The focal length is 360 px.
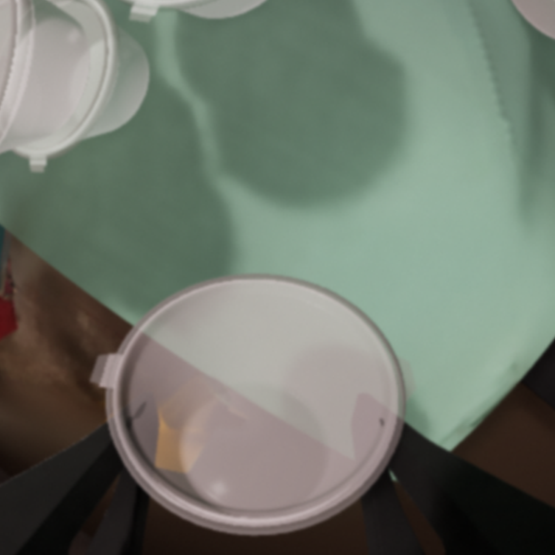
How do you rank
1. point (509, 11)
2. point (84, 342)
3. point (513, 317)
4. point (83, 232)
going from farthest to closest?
point (84, 342) > point (83, 232) > point (513, 317) > point (509, 11)

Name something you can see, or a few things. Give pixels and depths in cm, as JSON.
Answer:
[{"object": "plastic container", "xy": [232, 380], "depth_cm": 8.5}]

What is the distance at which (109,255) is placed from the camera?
0.175 metres

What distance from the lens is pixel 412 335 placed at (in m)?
0.159

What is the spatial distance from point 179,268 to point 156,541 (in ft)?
5.700

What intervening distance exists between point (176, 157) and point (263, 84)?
50 mm

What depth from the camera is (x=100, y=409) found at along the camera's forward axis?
1.027 meters

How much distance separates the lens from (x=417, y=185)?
138mm

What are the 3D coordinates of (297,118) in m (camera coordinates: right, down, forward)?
(0.009, -0.064, 0.138)

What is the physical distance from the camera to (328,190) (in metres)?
0.146

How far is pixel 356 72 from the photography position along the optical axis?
0.418ft

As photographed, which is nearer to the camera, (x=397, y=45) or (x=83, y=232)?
(x=397, y=45)

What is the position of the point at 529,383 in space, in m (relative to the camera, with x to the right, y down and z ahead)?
(0.423, 0.169, 0.487)

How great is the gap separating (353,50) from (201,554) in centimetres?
177.2

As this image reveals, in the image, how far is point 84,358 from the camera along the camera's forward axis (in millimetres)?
962

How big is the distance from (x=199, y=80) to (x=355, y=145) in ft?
0.235

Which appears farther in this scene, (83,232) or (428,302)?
(83,232)

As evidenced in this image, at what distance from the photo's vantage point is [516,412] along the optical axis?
767mm
